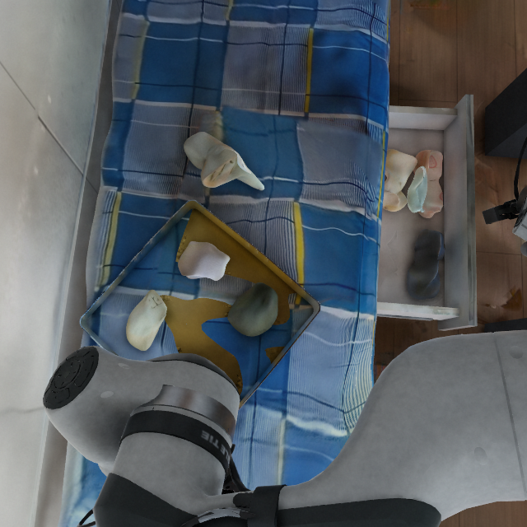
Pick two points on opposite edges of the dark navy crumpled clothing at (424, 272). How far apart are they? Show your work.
Physical span ~ 15.0 cm
Endpoints: (421, 299), (430, 229)
Span in the image = sqrt((430 - 421)**2 + (299 - 229)**2) = 71 px
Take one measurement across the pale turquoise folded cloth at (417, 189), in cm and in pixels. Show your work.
Physical span ~ 10.0 cm
Endpoints: (414, 212), (421, 166)
Span in the image = sqrt((421 - 414)**2 + (212 - 166)**2) = 47 px
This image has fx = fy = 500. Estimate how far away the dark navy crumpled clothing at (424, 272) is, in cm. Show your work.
Depth = focal length * physical span / span in the image = 500 * 15.0 / 71 = 105.6 cm
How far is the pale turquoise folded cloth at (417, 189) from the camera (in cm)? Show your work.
Depth = focal length * physical span / span in the image = 500 * 10.0 / 47 = 106.4 cm
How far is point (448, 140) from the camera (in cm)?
111.3
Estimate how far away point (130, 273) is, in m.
0.854
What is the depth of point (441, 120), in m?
1.102
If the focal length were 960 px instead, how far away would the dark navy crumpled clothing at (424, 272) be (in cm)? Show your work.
Depth = focal length * physical span / span in the image = 960 * 15.0 / 71 = 202.8 cm
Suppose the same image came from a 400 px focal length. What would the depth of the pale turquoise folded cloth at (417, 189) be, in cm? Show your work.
Depth = focal length * physical span / span in the image = 400 * 10.0 / 47 = 85.1 cm
